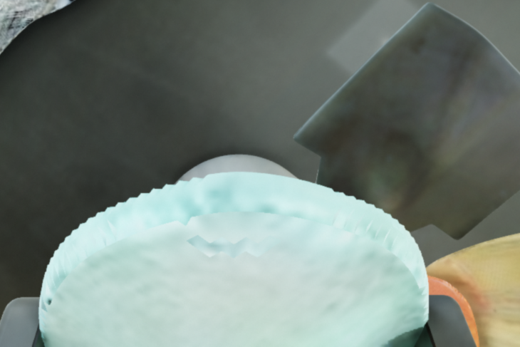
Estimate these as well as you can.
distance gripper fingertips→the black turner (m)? roughly 0.158 m
